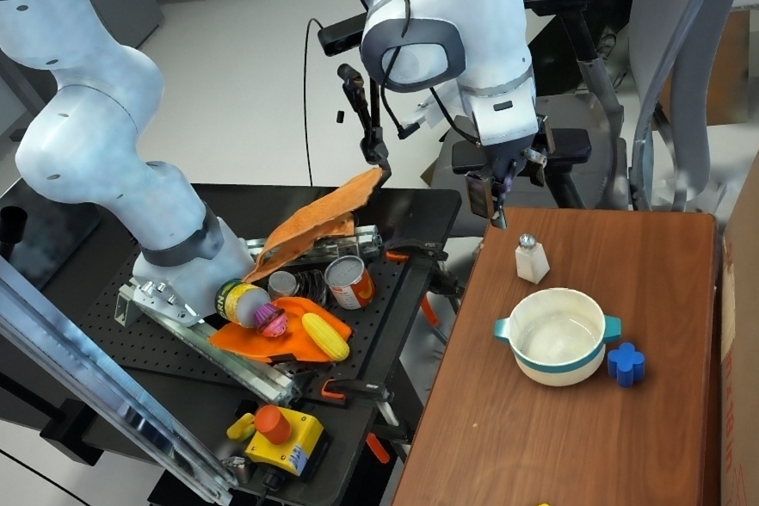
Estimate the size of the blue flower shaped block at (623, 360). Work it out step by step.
Actual size ≈ 4.8 cm
Edges: (616, 349), (635, 380)
Size in the image = √((635 - 616)² + (380 - 349)²) = 36 px
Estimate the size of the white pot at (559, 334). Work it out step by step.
Actual size ≈ 13.0 cm
Edges: (520, 367), (596, 303)
Size in the image = √((596 - 520)² + (367 - 303)²) = 99 px
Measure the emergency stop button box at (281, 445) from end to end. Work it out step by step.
Actual size ≈ 10.3 cm
Edges: (263, 485), (298, 412)
Size in the image = √((298 - 263)² + (485 - 412)²) = 81 px
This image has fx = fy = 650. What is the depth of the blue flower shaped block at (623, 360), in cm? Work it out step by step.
Distance from the camera = focal length × actual size / size in the image = 650 × 4.8 / 36 = 86.7 cm
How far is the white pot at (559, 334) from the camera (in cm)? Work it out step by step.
Distance from the camera = focal length × actual size / size in the image = 650 × 13.0 / 99 = 85.4 cm
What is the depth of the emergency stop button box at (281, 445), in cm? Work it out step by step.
Distance from the camera = focal length × actual size / size in the image = 650 × 10.3 / 81 = 82.7 cm
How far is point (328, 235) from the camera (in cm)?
105.9
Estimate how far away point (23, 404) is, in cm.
111.3
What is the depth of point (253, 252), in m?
1.130
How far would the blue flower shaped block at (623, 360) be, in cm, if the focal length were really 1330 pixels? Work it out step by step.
Distance from the camera = focal length × actual size / size in the image = 1330 × 4.8 / 36 = 177.3 cm
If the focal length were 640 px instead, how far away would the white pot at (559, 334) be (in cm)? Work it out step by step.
Distance from the camera = focal length × actual size / size in the image = 640 × 13.0 / 99 = 84.0 cm
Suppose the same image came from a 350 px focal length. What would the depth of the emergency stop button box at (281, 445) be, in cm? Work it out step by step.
Distance from the camera = focal length × actual size / size in the image = 350 × 10.3 / 81 = 44.5 cm
